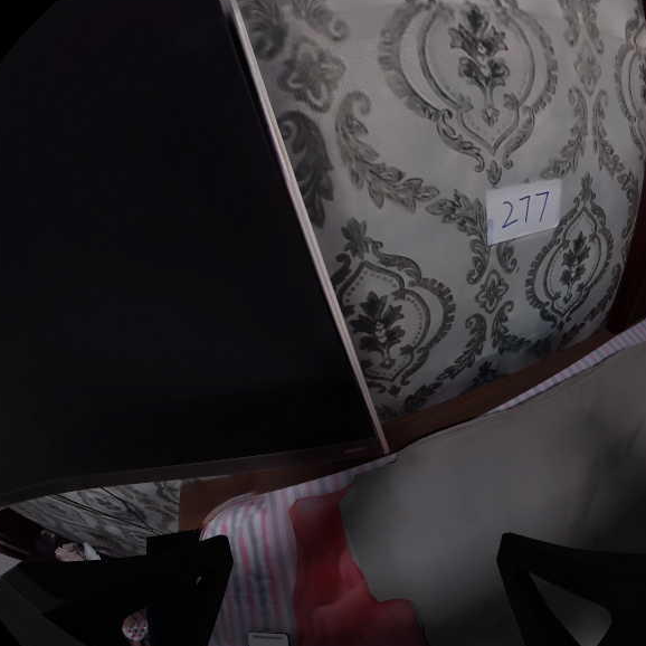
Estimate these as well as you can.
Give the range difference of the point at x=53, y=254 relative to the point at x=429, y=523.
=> -194 mm
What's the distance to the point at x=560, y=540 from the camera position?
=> 271 mm
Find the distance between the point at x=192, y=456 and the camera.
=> 375 mm
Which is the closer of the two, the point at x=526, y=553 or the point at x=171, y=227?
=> the point at x=526, y=553
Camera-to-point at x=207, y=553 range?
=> 74 mm
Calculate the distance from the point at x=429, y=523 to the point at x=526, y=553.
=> 395 mm
